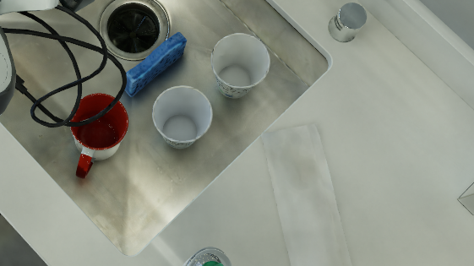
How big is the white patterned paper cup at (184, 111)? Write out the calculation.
Physical size ≈ 8.9 cm
Opposite edges: (158, 131), (206, 96)
Size in pixels = √((206 − 158)² + (131 − 96)²) = 59 px
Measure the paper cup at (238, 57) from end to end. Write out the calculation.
Physical size ≈ 9.0 cm
Opposite edges: (231, 33), (249, 90)
Size in pixels = √((249 − 231)² + (90 − 33)²) = 60 px
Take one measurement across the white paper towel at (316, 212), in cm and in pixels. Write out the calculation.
Physical size ≈ 8.2 cm
Opposite edges: (280, 221), (337, 207)
Size in pixels = √((337 − 280)² + (221 − 207)²) = 59 px
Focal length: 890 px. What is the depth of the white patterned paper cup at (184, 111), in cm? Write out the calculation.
Distance = focal length × physical size / size in pixels = 890 × 8.9 / 59 = 134.3 cm
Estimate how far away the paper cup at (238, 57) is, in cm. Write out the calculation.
Distance = focal length × physical size / size in pixels = 890 × 9.0 / 60 = 133.5 cm
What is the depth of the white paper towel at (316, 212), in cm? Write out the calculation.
Distance = focal length × physical size / size in pixels = 890 × 8.2 / 59 = 123.7 cm
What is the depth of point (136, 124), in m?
1.441
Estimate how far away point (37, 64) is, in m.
1.465
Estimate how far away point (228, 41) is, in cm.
137.8
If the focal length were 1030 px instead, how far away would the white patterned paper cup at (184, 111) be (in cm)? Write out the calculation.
Distance = focal length × physical size / size in pixels = 1030 × 8.9 / 59 = 155.4 cm
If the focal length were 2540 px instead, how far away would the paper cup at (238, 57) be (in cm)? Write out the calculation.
Distance = focal length × physical size / size in pixels = 2540 × 9.0 / 60 = 381.0 cm
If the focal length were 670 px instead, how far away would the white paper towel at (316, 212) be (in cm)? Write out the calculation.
Distance = focal length × physical size / size in pixels = 670 × 8.2 / 59 = 93.1 cm
